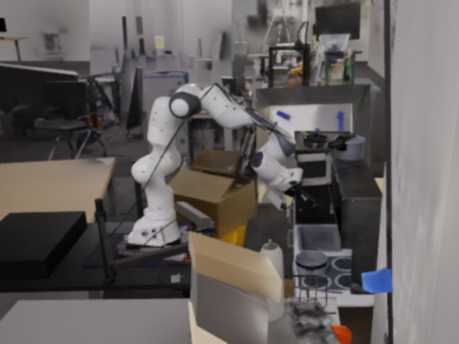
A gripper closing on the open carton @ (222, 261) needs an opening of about 8.5 centimetres.
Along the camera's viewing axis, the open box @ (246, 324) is 105.7 centimetres out.
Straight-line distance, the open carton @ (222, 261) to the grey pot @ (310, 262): 104.2 centimetres.
